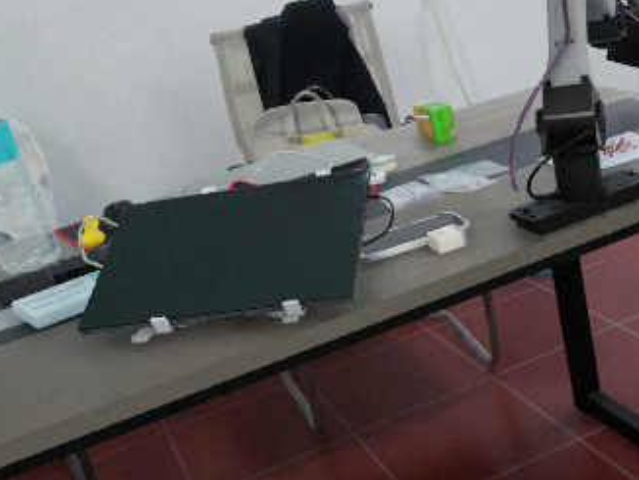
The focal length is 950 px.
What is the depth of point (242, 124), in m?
2.519
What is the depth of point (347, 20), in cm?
254.3
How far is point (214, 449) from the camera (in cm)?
241.7
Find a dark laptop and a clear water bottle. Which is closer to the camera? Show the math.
Dark laptop: pixel (251, 253), depth ≈ 119.9 cm
Clear water bottle: pixel (28, 224), depth ≈ 150.7 cm
Comparison: 119.9 < 150.7
Answer: dark laptop
